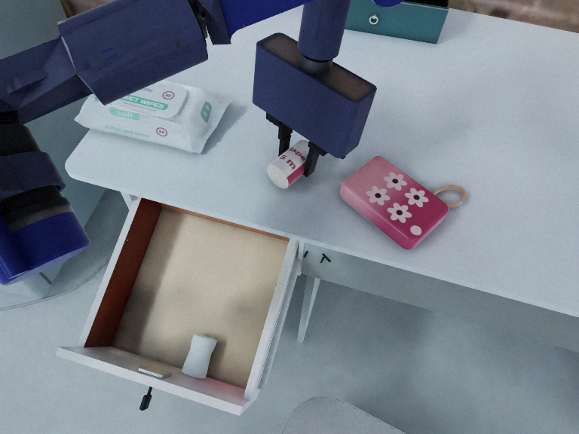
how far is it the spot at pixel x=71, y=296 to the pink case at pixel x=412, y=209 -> 107.6 cm
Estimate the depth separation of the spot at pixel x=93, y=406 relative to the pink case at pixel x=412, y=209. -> 53.3 cm
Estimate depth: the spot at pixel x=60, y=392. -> 113.1 cm
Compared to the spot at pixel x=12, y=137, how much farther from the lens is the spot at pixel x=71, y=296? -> 96.3 cm
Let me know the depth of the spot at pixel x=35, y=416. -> 109.9 cm
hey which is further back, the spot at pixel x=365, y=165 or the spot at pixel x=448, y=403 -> the spot at pixel x=448, y=403
